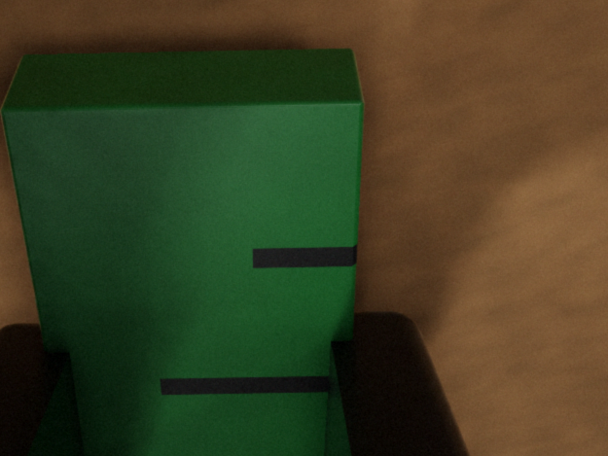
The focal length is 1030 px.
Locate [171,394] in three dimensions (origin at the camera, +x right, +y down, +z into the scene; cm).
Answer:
(-0.8, 1.1, 6.5)

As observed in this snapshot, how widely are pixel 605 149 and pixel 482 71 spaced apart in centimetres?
1.1

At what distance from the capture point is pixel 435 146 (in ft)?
0.24

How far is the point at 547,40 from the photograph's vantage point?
2.75 inches

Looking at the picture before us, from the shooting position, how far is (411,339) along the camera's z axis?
0.208ft

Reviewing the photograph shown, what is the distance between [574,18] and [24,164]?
3.7 centimetres

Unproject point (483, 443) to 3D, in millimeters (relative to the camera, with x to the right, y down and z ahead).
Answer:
(16, 19, 92)

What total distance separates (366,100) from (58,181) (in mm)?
25

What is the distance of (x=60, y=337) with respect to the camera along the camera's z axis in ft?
0.20

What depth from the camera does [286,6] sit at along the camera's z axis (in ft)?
0.22

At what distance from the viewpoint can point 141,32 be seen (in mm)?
68

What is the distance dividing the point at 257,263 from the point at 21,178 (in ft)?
0.05

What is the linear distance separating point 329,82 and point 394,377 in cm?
1.7

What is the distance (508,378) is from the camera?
87 millimetres

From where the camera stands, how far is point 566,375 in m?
0.09

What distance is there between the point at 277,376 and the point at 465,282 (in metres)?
0.02

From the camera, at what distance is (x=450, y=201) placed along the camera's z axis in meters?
0.08

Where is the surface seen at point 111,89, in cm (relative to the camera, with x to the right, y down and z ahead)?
(-1.0, -0.7, 5.4)
